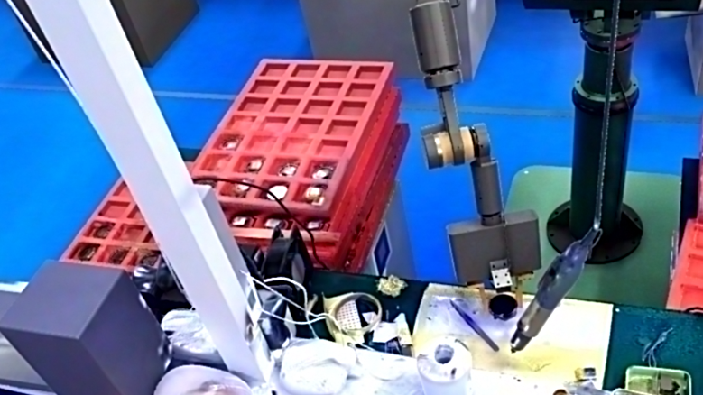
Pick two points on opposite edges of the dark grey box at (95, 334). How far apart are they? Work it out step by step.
Physical size ≈ 19.5 cm
Opposite edges: (44, 381), (140, 294)
Size in pixels = √((140 - 44)² + (381 - 294)²) = 130 px
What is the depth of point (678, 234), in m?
1.537
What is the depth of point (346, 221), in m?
1.471
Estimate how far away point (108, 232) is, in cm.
168.9
